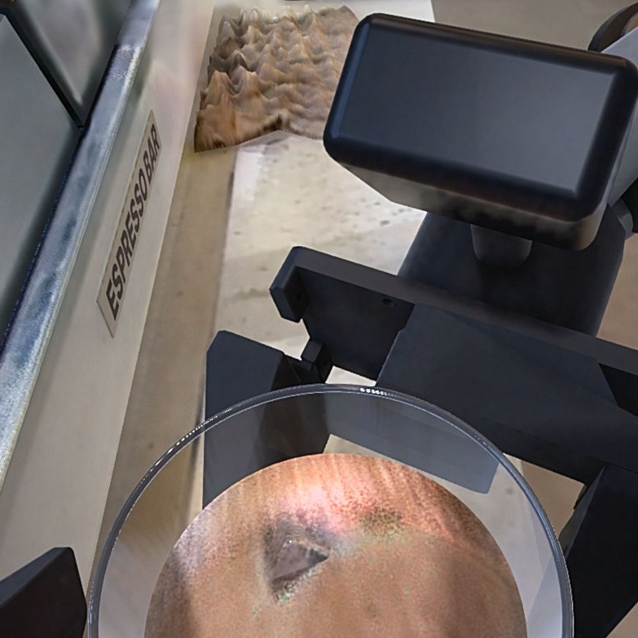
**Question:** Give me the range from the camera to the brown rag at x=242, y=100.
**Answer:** Approximately 0.459 m.

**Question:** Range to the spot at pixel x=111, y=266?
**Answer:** The depth is 0.268 m.

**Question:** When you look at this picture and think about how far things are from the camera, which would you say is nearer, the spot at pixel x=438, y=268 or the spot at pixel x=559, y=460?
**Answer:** The spot at pixel x=559, y=460 is nearer the lens.

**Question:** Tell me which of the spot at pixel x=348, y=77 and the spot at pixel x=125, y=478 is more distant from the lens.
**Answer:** The spot at pixel x=125, y=478 is farther.

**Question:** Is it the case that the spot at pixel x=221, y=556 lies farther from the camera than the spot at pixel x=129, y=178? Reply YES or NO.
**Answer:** NO.

